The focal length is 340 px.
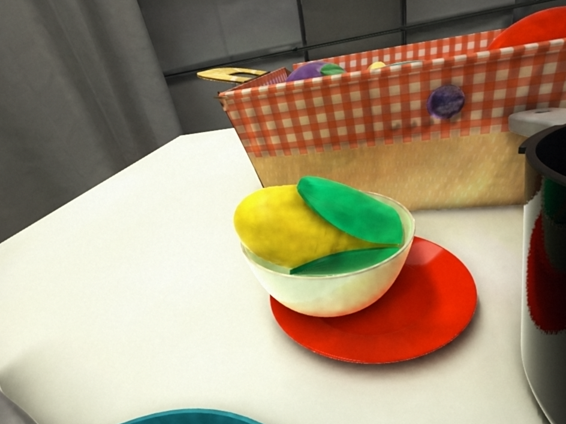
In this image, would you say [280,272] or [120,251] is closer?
[280,272]

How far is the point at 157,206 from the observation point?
33.9 centimetres

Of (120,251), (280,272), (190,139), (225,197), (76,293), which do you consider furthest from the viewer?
(190,139)

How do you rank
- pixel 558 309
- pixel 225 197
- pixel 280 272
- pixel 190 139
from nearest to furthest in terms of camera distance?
pixel 558 309, pixel 280 272, pixel 225 197, pixel 190 139

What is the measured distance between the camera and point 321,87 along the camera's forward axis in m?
0.195

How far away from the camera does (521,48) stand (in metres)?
0.164

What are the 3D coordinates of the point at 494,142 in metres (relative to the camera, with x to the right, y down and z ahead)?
(0.123, -0.040, 0.192)

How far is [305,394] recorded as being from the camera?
12.4cm

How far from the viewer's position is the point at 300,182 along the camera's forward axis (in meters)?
0.132

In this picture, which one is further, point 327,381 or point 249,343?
point 249,343

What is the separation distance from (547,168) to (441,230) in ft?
0.459

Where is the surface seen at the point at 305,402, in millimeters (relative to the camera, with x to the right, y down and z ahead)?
(8, 71, 121)

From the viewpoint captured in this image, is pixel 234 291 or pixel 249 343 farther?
pixel 234 291

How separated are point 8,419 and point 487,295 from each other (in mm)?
195

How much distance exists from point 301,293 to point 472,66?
14.7cm

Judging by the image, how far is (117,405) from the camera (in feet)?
0.449

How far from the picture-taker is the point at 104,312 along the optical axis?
0.645 feet

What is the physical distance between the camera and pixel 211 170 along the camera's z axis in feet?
1.373

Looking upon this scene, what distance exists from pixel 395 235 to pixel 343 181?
0.088 metres

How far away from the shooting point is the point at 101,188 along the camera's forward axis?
17.17 inches

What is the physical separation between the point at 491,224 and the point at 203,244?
0.639 feet

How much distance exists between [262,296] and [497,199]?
0.166m

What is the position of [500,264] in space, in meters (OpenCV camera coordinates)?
(0.113, 0.027, 0.169)
